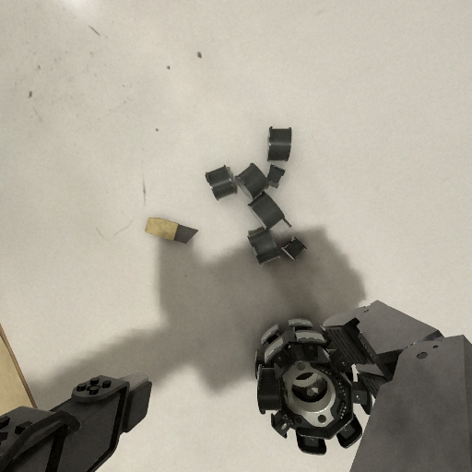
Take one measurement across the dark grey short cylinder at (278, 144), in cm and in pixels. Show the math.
Actual size ≈ 2.2 cm
Edges: (267, 144), (291, 145)
Size in the image = √((291 - 267)² + (145 - 144)²) = 24 px
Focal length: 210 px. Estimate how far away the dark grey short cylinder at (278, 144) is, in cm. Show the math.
Distance from the camera = focal length · actual size / size in the image = 210 · 2.2 / 24 = 19.3 cm
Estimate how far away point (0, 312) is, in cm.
24.0
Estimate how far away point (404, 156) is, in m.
0.214
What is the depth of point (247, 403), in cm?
21.4
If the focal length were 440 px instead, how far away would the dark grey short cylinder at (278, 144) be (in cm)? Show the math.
Distance from the camera = focal length · actual size / size in the image = 440 · 2.2 / 24 = 40.3 cm
